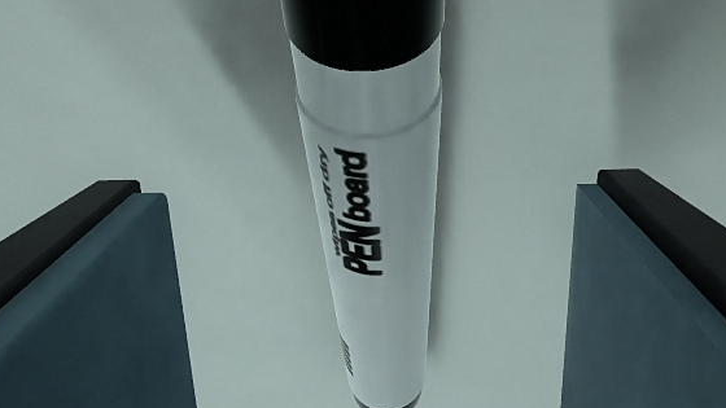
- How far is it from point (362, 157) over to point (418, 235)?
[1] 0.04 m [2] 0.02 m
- [2]
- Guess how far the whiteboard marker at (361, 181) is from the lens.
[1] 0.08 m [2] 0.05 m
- [1]
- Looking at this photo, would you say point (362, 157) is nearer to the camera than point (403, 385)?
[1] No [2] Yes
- [2]
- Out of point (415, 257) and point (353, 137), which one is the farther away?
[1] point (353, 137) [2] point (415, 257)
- [2]
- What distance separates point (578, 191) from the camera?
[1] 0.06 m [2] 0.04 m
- [1]
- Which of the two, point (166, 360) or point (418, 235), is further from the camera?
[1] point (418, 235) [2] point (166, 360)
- [1]
